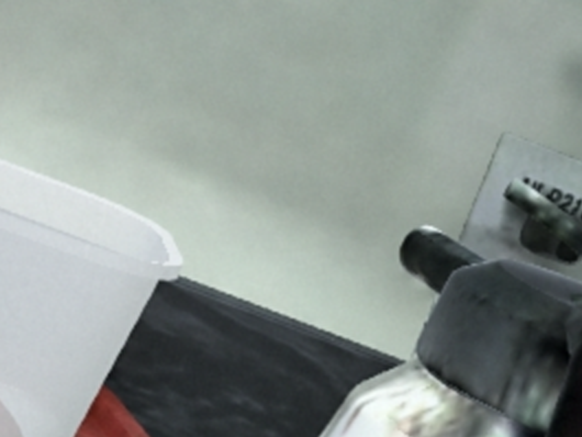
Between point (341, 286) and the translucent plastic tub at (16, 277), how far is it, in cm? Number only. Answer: 19.9
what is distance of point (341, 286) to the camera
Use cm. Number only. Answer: 69.5
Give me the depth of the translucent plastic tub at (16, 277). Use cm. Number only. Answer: 52.6
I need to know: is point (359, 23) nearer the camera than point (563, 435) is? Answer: no
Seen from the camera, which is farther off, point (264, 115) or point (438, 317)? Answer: point (264, 115)
